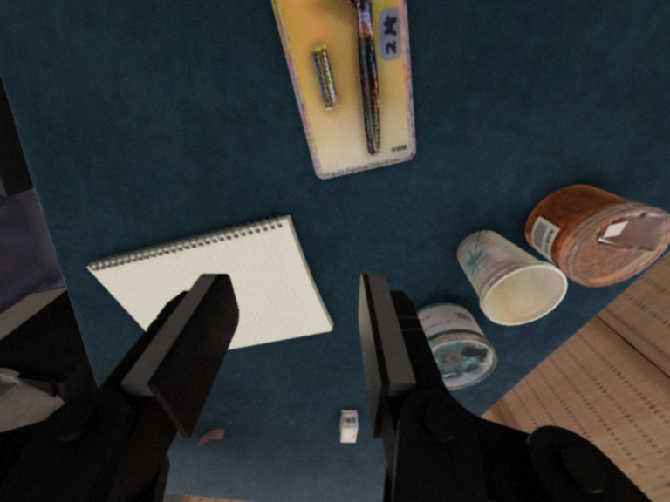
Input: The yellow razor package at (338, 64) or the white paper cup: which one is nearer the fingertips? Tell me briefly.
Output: The yellow razor package.
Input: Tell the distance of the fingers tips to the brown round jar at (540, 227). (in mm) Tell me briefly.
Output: Estimated at 299 mm.
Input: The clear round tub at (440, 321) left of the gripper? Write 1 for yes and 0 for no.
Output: 0
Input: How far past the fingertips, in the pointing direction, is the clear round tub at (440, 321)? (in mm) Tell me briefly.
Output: Still 173 mm.
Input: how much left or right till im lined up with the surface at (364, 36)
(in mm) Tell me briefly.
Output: From here, 34 mm to the right.
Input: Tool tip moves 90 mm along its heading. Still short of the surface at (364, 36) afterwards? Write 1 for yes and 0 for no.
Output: 1
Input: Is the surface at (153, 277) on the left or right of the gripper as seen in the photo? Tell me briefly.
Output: Should be left.
